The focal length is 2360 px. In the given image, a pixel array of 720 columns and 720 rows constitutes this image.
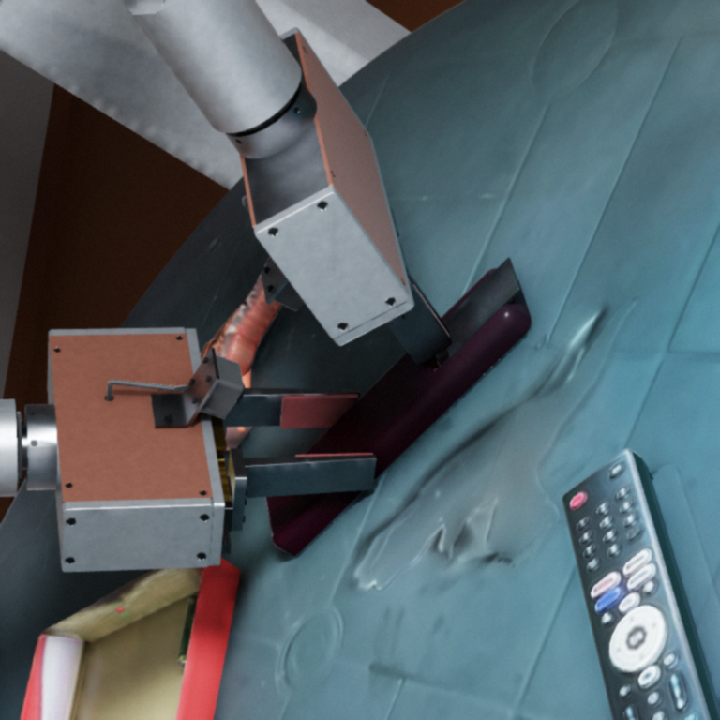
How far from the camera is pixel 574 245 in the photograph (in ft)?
4.086

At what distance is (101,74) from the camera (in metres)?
1.644

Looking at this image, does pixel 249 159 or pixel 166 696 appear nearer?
pixel 249 159

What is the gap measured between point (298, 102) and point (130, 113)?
1.783 feet

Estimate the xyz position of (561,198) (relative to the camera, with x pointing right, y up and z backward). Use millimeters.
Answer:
(109, 87, -1276)

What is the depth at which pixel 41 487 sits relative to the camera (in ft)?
4.134

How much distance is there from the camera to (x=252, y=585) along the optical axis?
4.397 ft

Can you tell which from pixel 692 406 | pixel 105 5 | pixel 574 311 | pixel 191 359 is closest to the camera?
pixel 692 406

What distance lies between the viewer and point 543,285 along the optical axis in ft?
4.103

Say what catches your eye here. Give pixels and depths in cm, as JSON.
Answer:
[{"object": "long dark maroon bar", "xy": [402, 419], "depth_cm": 126.6}, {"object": "remote control", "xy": [615, 589], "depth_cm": 105.4}]

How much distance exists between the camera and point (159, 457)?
1236 millimetres

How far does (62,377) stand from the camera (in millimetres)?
1282

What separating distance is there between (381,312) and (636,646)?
0.726 feet

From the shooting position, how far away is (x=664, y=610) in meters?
1.024

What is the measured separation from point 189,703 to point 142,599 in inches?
4.85

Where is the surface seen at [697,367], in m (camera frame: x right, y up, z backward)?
(0.160, -0.003, -1.118)

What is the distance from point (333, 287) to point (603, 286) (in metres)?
0.155

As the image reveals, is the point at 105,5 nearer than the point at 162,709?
No
